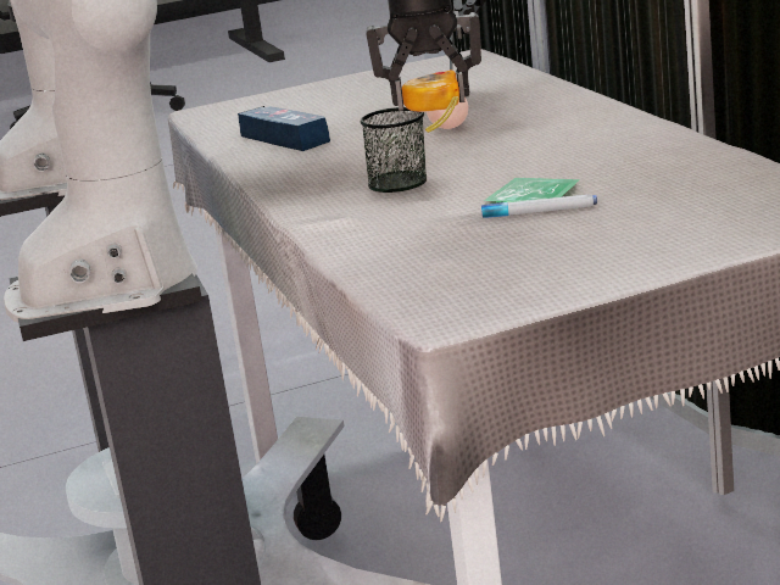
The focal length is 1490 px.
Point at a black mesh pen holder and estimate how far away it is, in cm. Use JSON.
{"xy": [390, 178], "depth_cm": 196.5}
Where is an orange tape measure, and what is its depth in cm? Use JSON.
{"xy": [428, 87], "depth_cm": 180.0}
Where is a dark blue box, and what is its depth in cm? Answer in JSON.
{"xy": [307, 126], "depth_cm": 220.5}
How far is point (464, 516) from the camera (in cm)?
163.5
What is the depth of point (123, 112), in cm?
162.8
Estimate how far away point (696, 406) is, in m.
2.52
